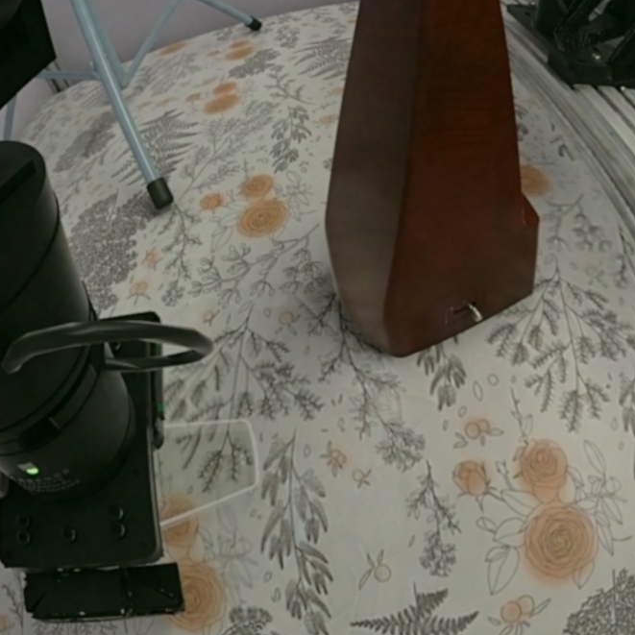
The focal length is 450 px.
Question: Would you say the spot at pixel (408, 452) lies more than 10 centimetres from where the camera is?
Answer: Yes

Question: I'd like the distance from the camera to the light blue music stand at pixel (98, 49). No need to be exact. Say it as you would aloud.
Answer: Thirty-two centimetres

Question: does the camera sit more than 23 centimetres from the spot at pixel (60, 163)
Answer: Yes

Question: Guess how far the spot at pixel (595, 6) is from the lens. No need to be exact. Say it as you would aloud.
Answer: Sixteen centimetres

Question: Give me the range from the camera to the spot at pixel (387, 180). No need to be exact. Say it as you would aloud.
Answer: Seventeen centimetres

